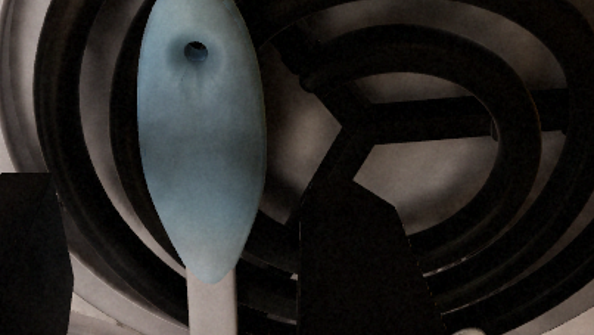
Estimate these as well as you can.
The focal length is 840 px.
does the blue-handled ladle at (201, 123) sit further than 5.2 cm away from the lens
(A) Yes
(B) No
(A) Yes
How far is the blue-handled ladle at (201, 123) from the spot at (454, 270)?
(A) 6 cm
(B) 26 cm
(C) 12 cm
(A) 6 cm
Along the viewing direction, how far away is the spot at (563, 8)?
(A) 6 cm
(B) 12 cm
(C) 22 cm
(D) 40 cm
(B) 12 cm
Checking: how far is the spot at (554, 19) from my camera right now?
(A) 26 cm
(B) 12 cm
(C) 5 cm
(B) 12 cm
